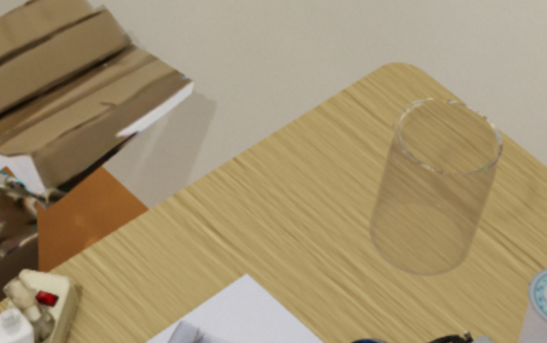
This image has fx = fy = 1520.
**Between the spot at pixel (x=6, y=137) and the clear jar near (x=438, y=164), which is nearer the lens?
1) the spot at pixel (x=6, y=137)
2) the clear jar near (x=438, y=164)**
2

**how far between the spot at pixel (x=37, y=336) and the clear jar near (x=438, y=164)
1) 0.83 meters
2) 0.43 meters
3) 1.60 meters
4) 0.23 meters**
2

**Tell me the distance between the camera and the spot at pixel (x=104, y=106).
1) 3.86 meters
2) 1.98 meters**
2

**Estimate the distance from the camera to the spot at pixel (x=37, y=336).
1) 2.72 meters
2) 1.33 meters**
2

**depth from camera for the spot at pixel (x=259, y=320)
1) 1.42 meters
2) 0.90 meters**
1

**Along the viewing direction, how far away is the spot at pixel (x=220, y=333)?
1) 1.40 meters
2) 0.94 meters
3) 0.43 meters
4) 0.63 meters**
1

